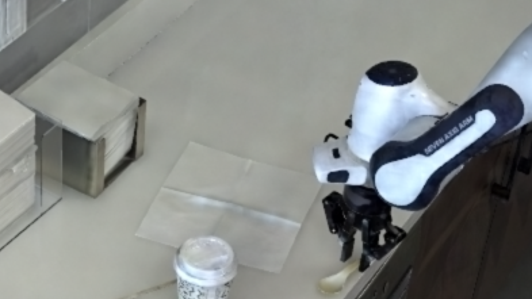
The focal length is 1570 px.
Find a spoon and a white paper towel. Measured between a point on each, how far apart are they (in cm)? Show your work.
Spoon: at (336, 283), depth ≈ 234.7 cm
White paper towel: at (196, 206), depth ≈ 245.7 cm
Difference in the image plane ≈ 23.9 cm
Depth difference = 245.7 - 234.7 = 11.0 cm
Straight-line distance = √(difference in the image plane² + depth difference²) = √(23.9² + 11.0²) = 26.3 cm
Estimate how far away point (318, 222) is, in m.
2.454
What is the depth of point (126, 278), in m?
2.324
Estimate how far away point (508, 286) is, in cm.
364.8
